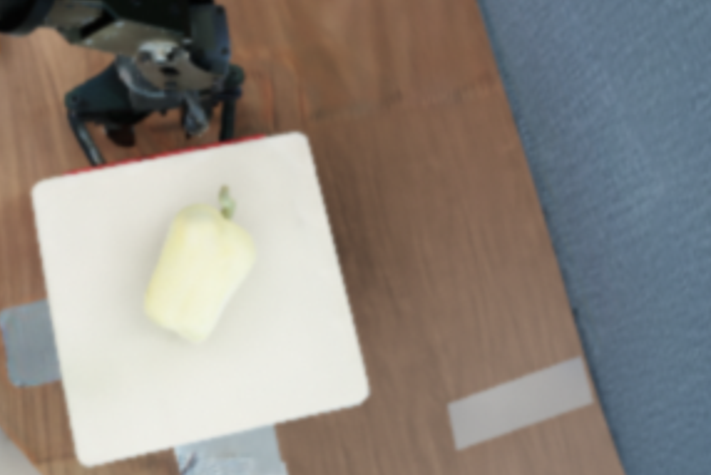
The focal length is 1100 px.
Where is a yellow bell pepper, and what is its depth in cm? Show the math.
Pixel: (207, 244)
Opposite edges: (170, 328), (233, 201)
Span in pixels = sqrt((233 - 170)^2 + (328 - 201)^2) = 142 px
Real span ≈ 7.1 cm
Depth = focal length * real span / span in pixels = 1100 * 7.1 / 142 = 55.0 cm
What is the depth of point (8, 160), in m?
0.692
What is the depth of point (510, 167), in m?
0.718
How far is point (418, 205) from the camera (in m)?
0.706
